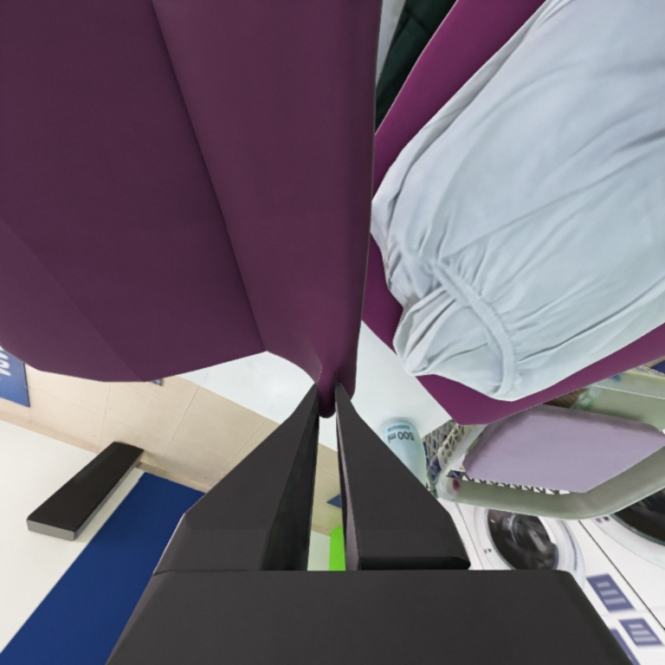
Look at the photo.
| point (x=508, y=235) distance to camera | 13.7 cm. |
| more distant: point (x=175, y=216) or the lilac towel at (x=559, y=443) | The lilac towel at (x=559, y=443). |
| range to point (x=241, y=32) | 7.0 cm. |
| front-most of point (x=106, y=237), point (x=641, y=429) | Point (x=106, y=237). |
| point (x=417, y=598) depth | 3.0 cm. |
